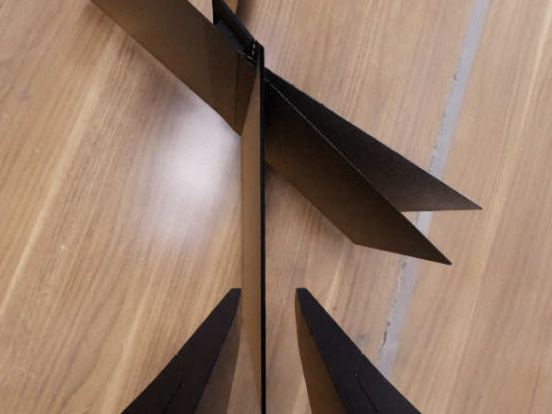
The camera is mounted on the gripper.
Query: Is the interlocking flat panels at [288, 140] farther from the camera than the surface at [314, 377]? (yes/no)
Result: Yes.
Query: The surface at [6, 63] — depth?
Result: Approximately 7.8 inches.
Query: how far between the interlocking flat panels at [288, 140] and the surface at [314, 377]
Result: Approximately 5.1 inches.
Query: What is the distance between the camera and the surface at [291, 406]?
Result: Approximately 9.3 inches.
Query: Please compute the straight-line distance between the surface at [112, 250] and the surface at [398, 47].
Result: Approximately 14.4 inches.
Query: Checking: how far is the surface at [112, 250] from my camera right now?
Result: Approximately 8.2 inches.
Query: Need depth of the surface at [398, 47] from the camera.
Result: Approximately 10.8 inches.
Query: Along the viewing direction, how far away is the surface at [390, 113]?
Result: Approximately 10.6 inches.
